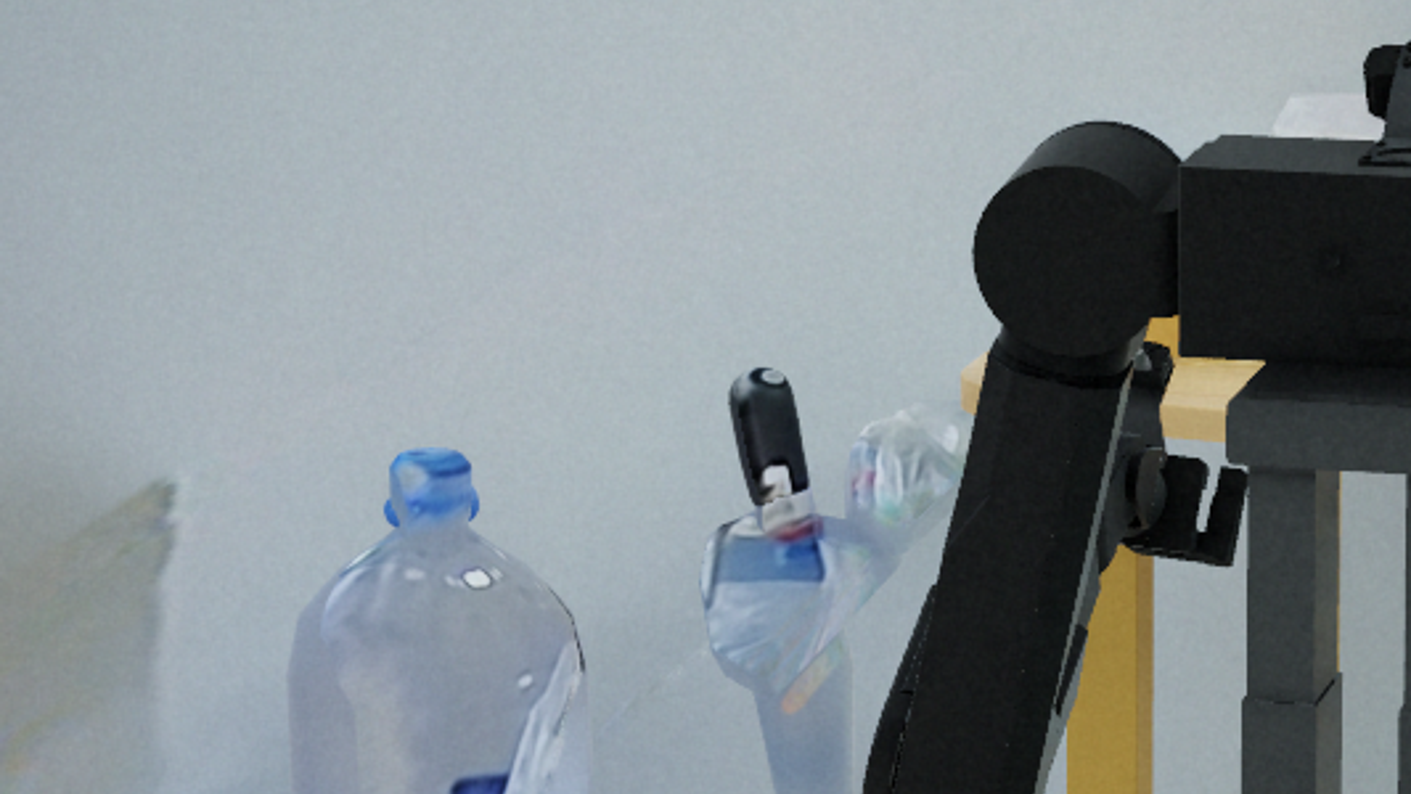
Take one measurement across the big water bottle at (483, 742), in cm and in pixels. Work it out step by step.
Actual size ≈ 26.1 cm
Opposite edges: (289, 750), (589, 738)
Size in the image = √((589 - 289)² + (750 - 738)²) = 300 px
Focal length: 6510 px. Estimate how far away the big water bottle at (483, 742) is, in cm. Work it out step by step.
Depth = focal length · actual size / size in the image = 6510 · 26.1 / 300 = 566.4 cm
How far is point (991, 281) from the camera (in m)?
3.928
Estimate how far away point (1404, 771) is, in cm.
381.3
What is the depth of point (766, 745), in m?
5.514
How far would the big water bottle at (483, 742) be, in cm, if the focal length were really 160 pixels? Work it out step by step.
Depth = focal length · actual size / size in the image = 160 · 26.1 / 300 = 13.9 cm
